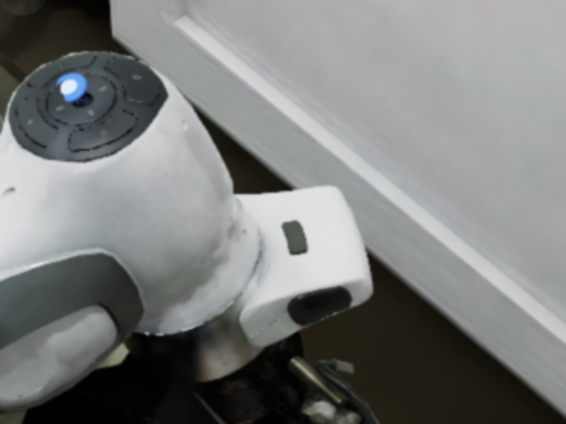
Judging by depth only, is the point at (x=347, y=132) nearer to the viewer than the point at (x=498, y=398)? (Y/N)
Y
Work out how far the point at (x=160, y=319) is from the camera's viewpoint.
1084 millimeters
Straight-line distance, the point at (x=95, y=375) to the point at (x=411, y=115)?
207 millimeters
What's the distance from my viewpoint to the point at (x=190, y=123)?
1032 millimeters
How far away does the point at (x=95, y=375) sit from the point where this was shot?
1144 millimeters
